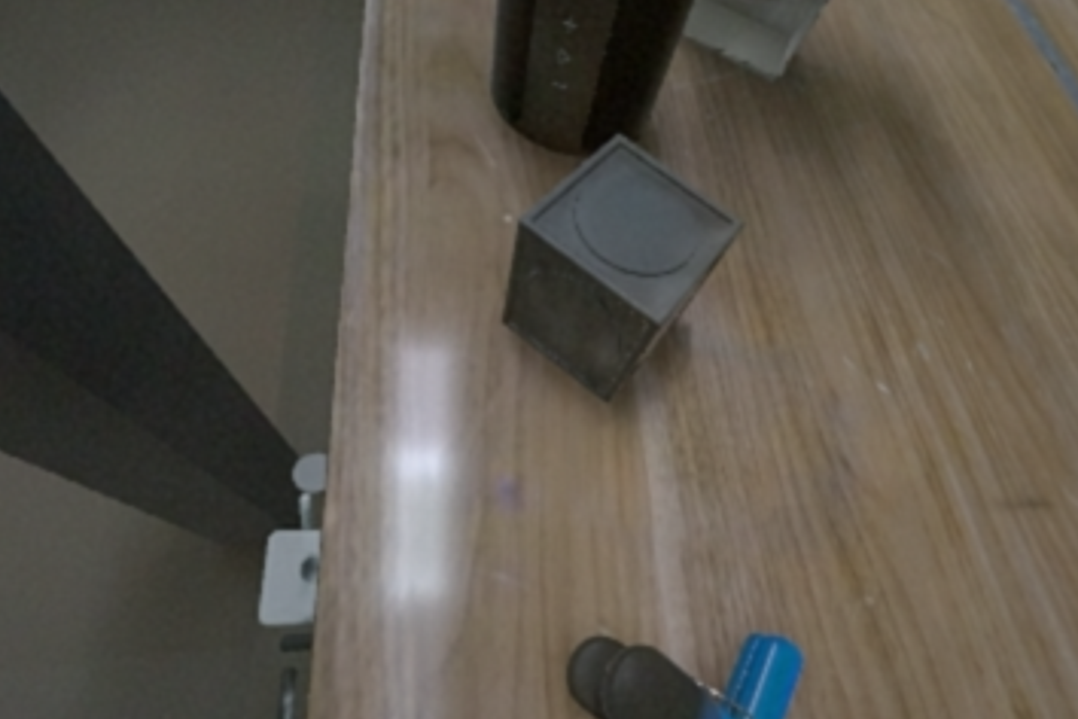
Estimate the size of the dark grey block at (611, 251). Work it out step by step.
True size: about 7.6 cm
Edges: (537, 349), (672, 173)
Size in the image = sqrt((672 - 537)^2 + (349 - 173)^2) = 222 px
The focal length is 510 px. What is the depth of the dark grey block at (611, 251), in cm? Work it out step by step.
Depth = focal length * true size / size in the image = 510 * 7.6 / 222 = 17.5 cm
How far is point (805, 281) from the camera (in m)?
0.240
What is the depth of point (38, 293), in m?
0.344
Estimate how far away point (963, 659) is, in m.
0.184
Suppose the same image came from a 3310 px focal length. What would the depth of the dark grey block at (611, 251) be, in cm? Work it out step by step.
Depth = focal length * true size / size in the image = 3310 * 7.6 / 222 = 113.3 cm
